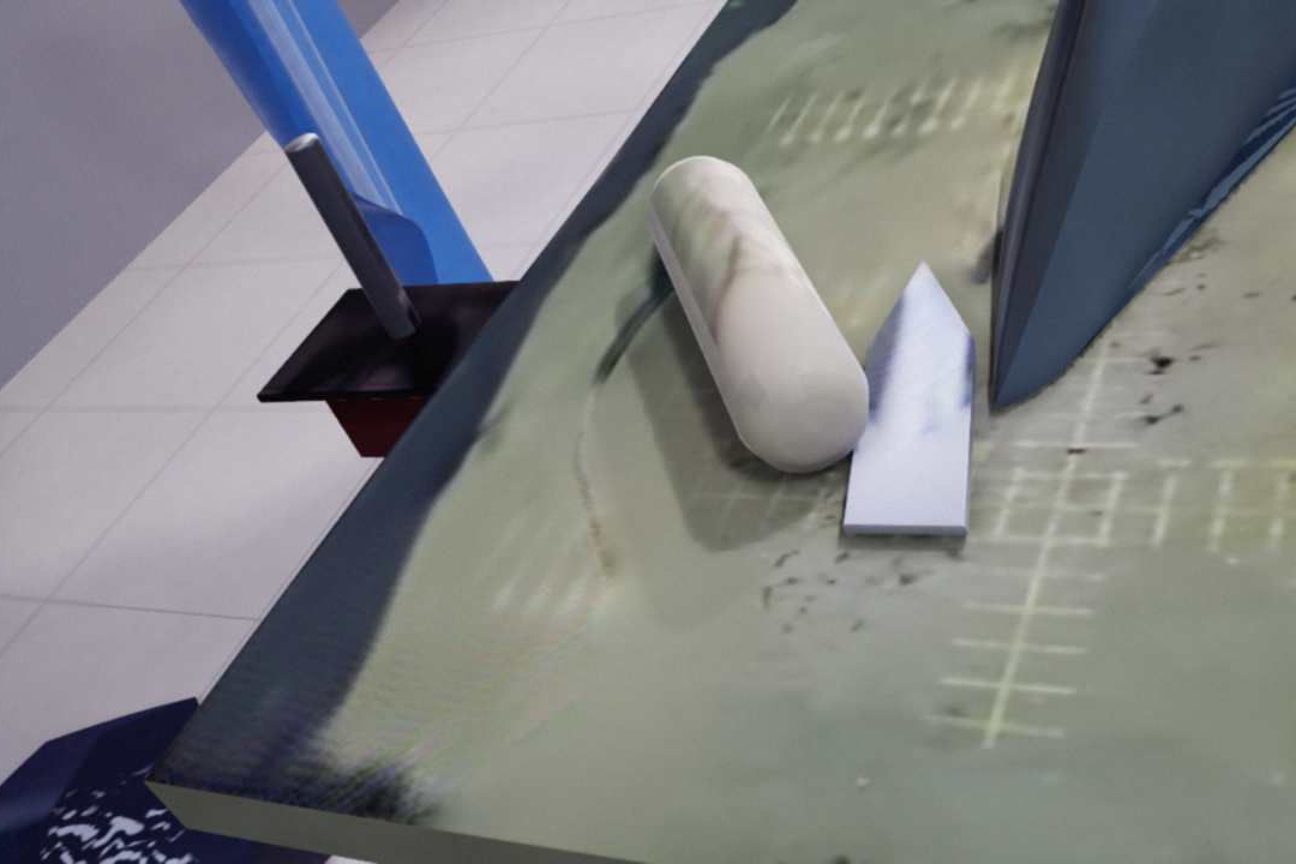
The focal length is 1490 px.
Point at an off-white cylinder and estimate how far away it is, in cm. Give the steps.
Position in the image: (761, 291)
Edges: (697, 338), (813, 287)
Size in the image = √((813 − 697)² + (338 − 287)²) = 127 px
Real size ≈ 3.4 cm
Depth = focal length × real size ÷ size in the image = 1490 × 3.4 ÷ 127 = 39.9 cm
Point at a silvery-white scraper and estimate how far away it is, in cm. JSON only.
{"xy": [917, 343], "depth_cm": 39.7}
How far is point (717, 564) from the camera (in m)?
0.365
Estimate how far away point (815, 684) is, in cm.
32.5
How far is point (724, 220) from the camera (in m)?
0.418
